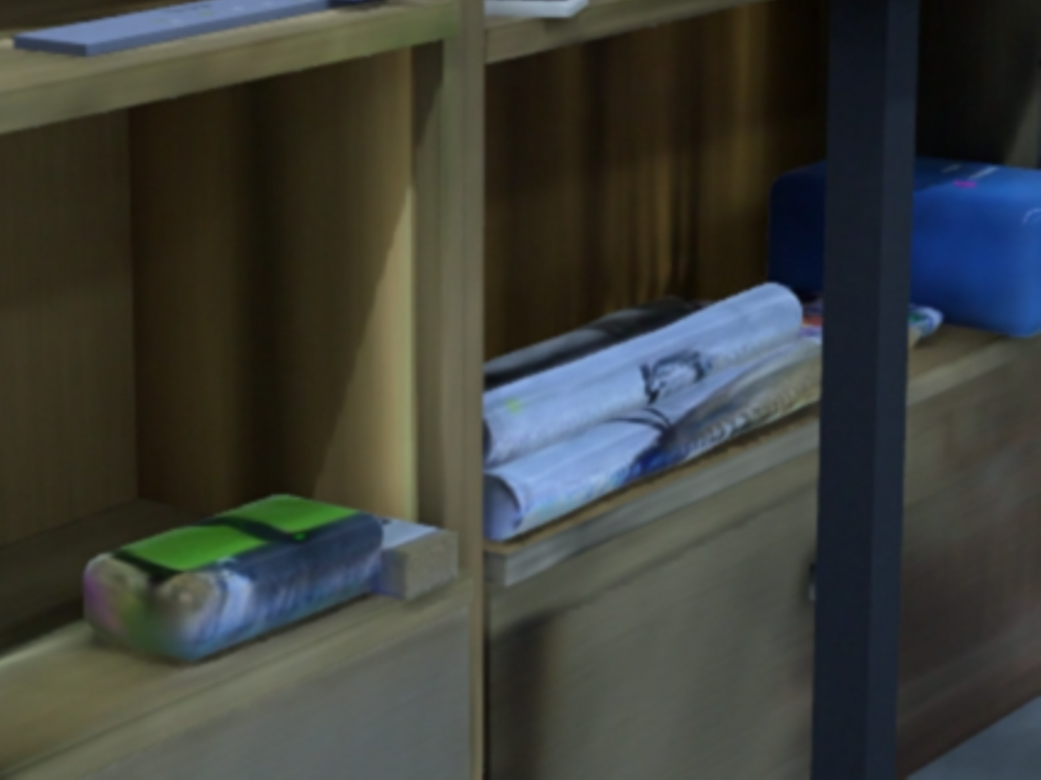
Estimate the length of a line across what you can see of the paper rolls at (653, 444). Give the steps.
Actual span ≈ 4.9 cm
Opposite edges: (639, 411), (664, 469)
Span in pixels = √((664 - 639)² + (469 - 411)²) = 63 px
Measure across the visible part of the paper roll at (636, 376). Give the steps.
Actual span ≈ 5.2 cm
Opposite edges: (623, 342), (648, 405)
Span in pixels = √((648 - 623)² + (405 - 342)²) = 68 px
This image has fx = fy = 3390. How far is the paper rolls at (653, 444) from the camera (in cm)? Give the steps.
Distance = focal length × actual span / span in pixels = 3390 × 4.9 / 63 = 263.7 cm
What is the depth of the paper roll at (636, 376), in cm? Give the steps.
Distance = focal length × actual span / span in pixels = 3390 × 5.2 / 68 = 259.2 cm
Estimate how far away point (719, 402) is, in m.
2.634
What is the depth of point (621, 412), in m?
2.567
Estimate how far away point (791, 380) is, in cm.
270.7
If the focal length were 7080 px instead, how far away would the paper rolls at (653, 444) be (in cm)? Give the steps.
Distance = focal length × actual span / span in pixels = 7080 × 4.9 / 63 = 550.7 cm
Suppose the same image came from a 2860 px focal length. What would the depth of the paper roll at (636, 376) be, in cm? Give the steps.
Distance = focal length × actual span / span in pixels = 2860 × 5.2 / 68 = 218.7 cm
